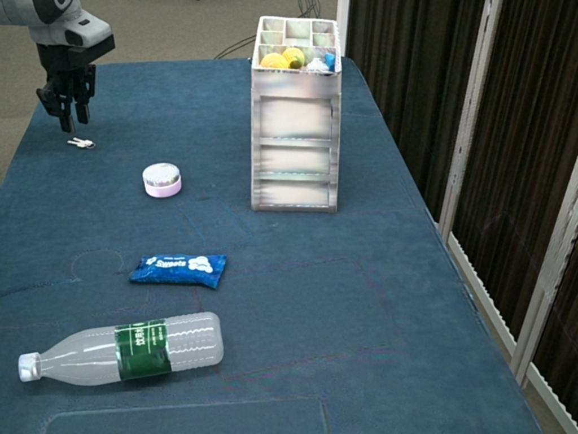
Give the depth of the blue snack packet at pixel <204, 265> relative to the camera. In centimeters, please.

89.5 cm from the camera.

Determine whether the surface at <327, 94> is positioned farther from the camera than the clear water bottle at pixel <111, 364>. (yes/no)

Yes.

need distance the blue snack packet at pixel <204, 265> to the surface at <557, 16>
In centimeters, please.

I'd say 93.7 cm.

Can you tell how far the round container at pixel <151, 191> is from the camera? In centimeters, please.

The camera is 105.0 cm from the round container at pixel <151, 191>.

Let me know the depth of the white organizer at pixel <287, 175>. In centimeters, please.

The depth is 98.3 cm.

